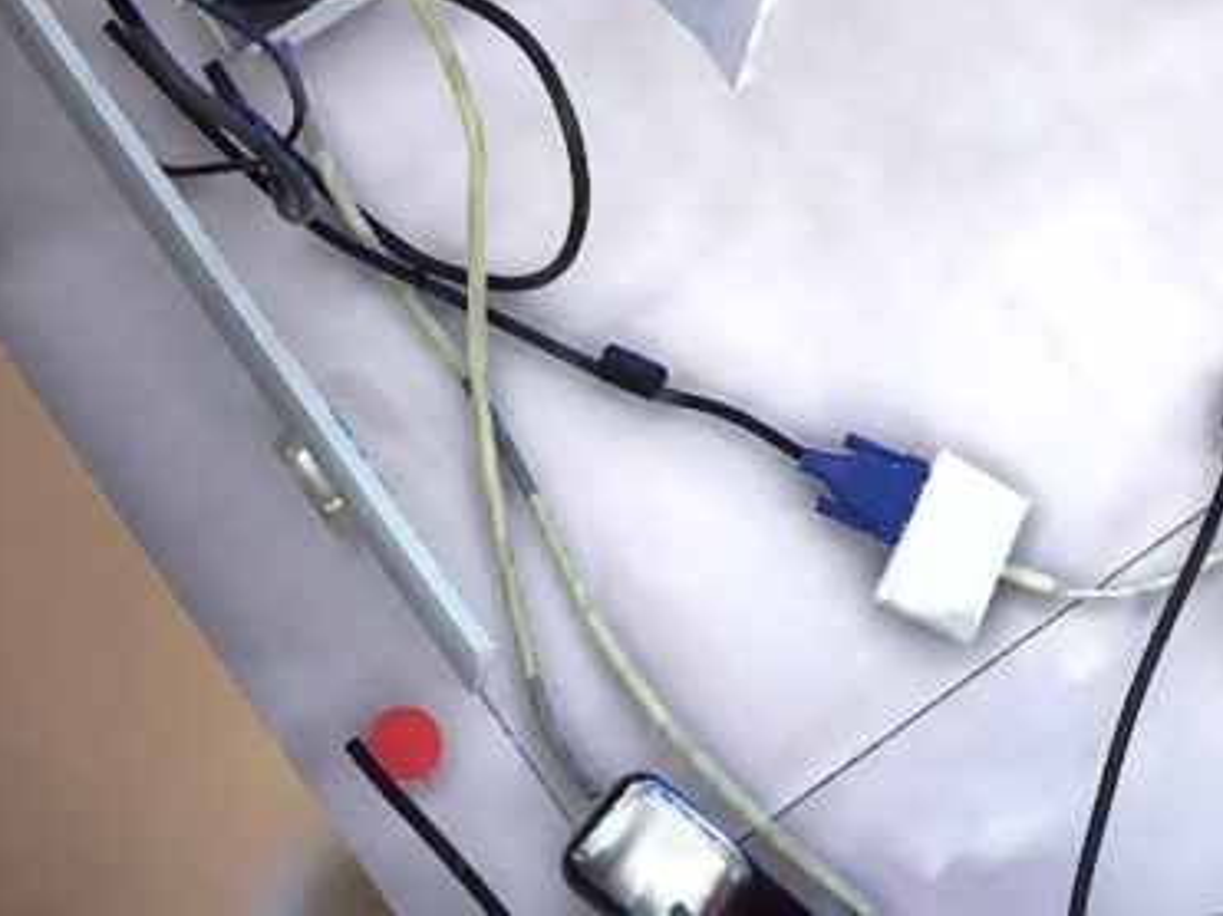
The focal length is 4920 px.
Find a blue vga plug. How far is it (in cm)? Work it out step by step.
Pixel: (871, 495)
Endpoints: (804, 454), (912, 508)
Apparent size = √((912 - 804)² + (508 - 454)²) = 121 px
Physical size ≈ 4.3 cm
Depth = focal length · physical size / apparent size = 4920 · 4.3 / 121 = 174.8 cm
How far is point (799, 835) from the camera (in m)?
1.743
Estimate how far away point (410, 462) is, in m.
1.744
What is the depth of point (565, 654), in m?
1.741
